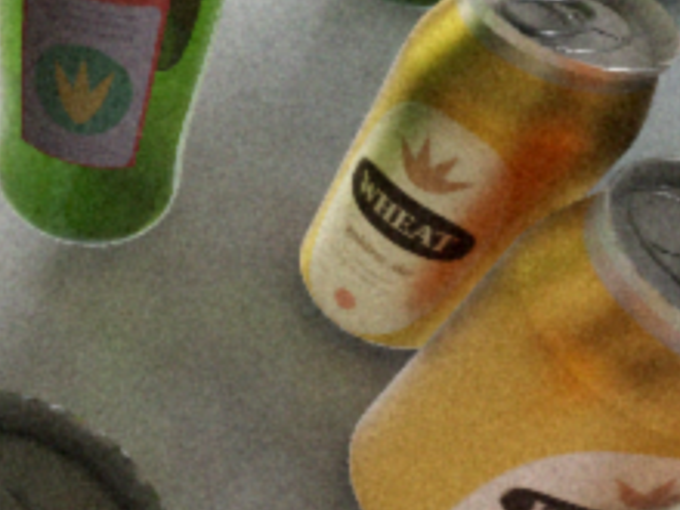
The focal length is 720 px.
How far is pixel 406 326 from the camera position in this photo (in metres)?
0.26

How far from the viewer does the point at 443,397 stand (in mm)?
186

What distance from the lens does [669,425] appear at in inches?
6.08

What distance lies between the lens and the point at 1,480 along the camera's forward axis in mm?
81

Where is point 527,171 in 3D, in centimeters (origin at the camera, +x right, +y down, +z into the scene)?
(4.2, -1.9, 21.3)

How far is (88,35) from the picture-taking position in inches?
7.56

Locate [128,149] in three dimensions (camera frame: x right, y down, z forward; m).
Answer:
(-0.067, -0.033, 0.224)

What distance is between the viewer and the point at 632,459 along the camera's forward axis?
0.526 feet

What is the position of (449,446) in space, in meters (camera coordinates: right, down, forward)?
(0.024, 0.047, 0.185)

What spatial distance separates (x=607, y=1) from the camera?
23.6cm

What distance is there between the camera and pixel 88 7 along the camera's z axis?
0.19 meters

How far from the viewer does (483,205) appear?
0.725ft
